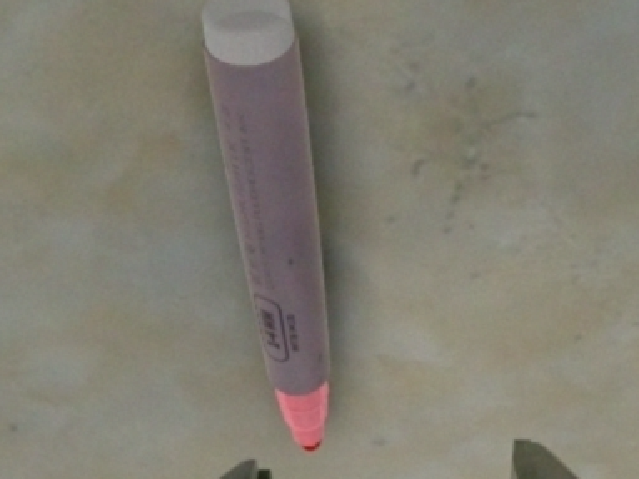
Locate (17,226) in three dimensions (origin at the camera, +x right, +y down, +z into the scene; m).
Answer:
(-0.046, -0.002, 0.174)

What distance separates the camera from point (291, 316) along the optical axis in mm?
174

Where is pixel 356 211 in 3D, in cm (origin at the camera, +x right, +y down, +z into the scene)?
(0.6, -0.5, 17.4)

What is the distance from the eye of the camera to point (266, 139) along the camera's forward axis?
0.146 meters

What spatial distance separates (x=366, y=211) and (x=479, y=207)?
0.72 inches

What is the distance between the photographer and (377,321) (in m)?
0.196

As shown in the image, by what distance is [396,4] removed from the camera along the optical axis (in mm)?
146

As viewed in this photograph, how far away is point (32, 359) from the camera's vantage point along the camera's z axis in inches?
7.83

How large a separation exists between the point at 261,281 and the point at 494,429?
79 mm

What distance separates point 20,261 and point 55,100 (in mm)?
35

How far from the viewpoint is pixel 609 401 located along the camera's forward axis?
0.718ft

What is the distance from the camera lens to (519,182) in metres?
0.171

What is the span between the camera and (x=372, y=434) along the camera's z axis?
0.223m

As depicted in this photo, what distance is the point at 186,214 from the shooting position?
0.173 meters

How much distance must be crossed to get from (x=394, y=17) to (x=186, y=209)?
0.155 ft

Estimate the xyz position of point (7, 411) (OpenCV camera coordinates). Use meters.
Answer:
(-0.058, 0.032, 0.210)
